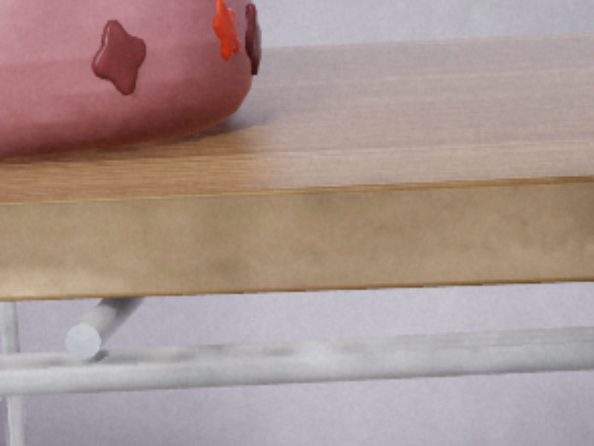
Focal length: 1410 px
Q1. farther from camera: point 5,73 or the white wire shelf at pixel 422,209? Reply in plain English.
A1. Point 5,73.

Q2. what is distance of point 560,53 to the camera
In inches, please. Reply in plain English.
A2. About 9.8 inches.

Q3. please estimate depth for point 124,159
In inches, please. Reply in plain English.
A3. The depth is 5.9 inches.

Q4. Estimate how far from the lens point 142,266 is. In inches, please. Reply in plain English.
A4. I'd estimate 5.0 inches.

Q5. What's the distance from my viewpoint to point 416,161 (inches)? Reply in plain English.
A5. I'd estimate 5.4 inches.

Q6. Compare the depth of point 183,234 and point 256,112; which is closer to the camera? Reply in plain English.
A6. The closer one is point 183,234.

